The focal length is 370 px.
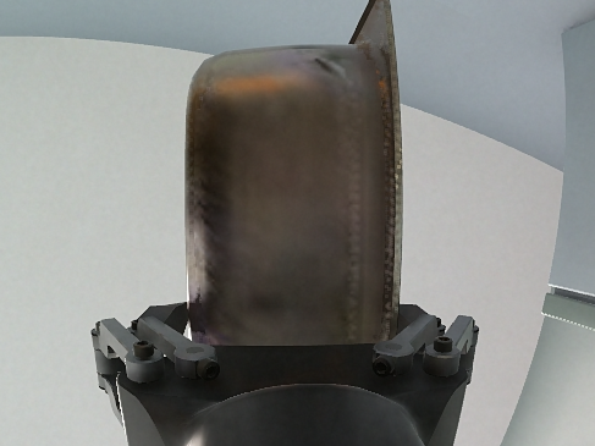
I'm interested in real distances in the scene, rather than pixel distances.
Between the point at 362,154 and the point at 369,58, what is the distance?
0.051 metres

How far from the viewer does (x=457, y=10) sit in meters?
0.805

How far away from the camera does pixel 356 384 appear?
84mm

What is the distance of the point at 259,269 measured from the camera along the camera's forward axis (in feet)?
0.521

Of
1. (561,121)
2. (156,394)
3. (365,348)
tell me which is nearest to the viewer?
(156,394)

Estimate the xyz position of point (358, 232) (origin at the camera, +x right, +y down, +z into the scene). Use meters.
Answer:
(0.026, 0.004, 0.159)

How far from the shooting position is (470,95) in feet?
4.285

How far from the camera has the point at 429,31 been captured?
37.26 inches

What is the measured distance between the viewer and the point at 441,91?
134.2cm

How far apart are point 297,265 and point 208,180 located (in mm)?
54

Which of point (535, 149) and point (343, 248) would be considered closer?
point (343, 248)

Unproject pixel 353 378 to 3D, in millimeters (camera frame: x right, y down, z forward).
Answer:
(15, 39, 87)

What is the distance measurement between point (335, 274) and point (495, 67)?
1208mm

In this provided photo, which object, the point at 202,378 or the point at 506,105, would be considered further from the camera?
the point at 506,105

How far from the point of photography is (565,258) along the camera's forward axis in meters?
0.677

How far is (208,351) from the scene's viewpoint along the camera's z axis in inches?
3.47

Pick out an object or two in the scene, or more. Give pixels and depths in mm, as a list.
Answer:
- metal tray (251, 227): 158 mm

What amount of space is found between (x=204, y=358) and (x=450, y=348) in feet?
0.204
